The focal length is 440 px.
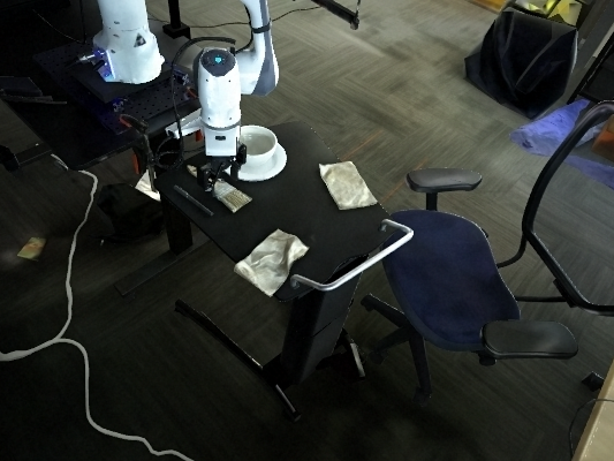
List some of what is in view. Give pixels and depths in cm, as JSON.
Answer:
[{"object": "crumpled beige cloth", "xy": [273, 261], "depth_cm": 103.1}, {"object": "paint brush", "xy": [232, 198], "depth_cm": 112.8}]

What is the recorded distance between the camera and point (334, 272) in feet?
3.49

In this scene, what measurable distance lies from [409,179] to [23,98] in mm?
1115

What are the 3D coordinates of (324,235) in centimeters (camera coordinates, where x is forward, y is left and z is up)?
(110.5, -4.2, -1.3)

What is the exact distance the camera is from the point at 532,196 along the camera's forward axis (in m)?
1.42

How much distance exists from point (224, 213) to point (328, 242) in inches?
10.75

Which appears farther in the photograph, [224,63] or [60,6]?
[60,6]

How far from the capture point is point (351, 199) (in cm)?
118.9

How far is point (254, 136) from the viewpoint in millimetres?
1259

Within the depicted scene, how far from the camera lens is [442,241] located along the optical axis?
1416 millimetres

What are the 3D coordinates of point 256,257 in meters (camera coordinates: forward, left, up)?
(1.029, 0.118, -0.063)

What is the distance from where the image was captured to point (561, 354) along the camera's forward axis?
105.6 cm

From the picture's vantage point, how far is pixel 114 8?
1053mm

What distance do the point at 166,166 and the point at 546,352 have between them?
37.88 inches

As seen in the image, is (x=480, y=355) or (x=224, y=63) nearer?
(x=224, y=63)

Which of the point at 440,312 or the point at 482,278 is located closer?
the point at 440,312

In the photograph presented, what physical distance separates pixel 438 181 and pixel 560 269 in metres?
0.43

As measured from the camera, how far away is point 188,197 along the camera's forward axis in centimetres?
112.1
